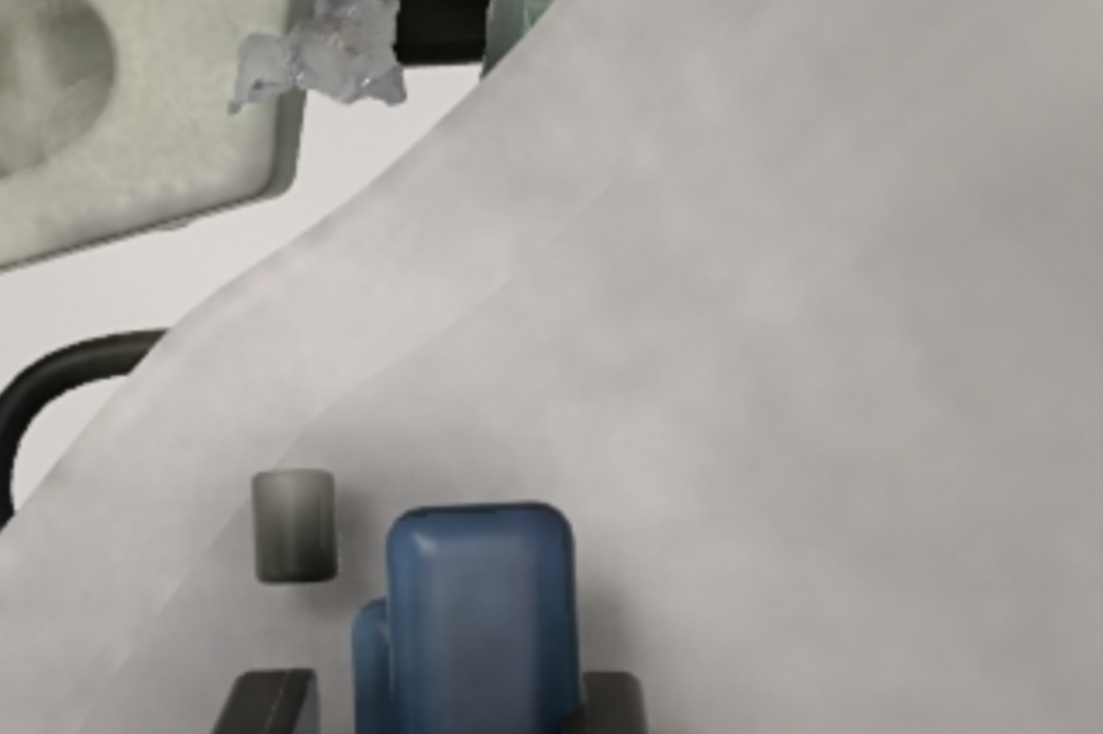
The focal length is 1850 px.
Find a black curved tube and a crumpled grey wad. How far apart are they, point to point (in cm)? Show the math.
Black curved tube: pixel (49, 373), depth ≈ 21.1 cm
Crumpled grey wad: pixel (342, 8), depth ≈ 19.3 cm
Difference in the image plane ≈ 5.2 cm
Depth difference = 21.1 − 19.3 = 1.8 cm
Distance = √(difference in the image plane² + depth difference²) = √(5.2² + 1.8²) = 5.5 cm
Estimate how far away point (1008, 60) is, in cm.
16.6
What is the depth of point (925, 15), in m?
0.165
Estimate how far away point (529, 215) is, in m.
0.162
